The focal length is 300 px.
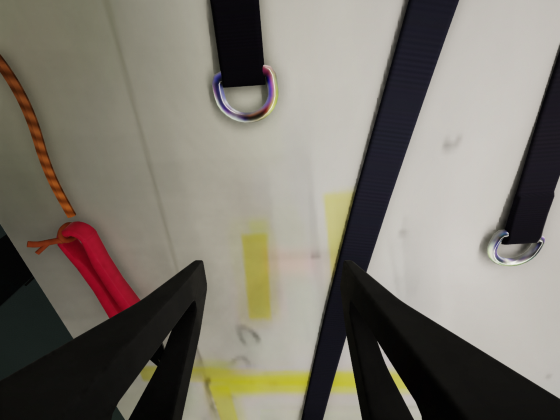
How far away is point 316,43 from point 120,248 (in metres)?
0.135

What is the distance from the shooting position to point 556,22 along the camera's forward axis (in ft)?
0.343

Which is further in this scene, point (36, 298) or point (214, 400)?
point (36, 298)

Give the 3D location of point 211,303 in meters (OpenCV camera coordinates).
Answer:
(-0.040, 0.055, 0.176)

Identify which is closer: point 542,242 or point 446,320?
point 542,242

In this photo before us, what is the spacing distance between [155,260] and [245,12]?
0.408 ft

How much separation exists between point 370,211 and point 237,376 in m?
0.154

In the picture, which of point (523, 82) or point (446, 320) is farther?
point (446, 320)

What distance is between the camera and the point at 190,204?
143 mm

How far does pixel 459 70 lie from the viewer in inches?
4.43

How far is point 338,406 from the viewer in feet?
0.744

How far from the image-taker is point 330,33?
0.108 metres

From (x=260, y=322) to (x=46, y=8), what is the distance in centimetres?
17.5

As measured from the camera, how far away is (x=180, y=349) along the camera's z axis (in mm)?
94

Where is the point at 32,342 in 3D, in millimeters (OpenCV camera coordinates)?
(-1127, 605, 1360)

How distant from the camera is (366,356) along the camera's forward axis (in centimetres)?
9.3

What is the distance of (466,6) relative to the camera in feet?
0.337

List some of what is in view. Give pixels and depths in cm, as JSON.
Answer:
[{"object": "orange braided cord", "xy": [29, 113], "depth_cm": 12.0}, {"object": "black strap", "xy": [242, 67], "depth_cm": 10.9}]
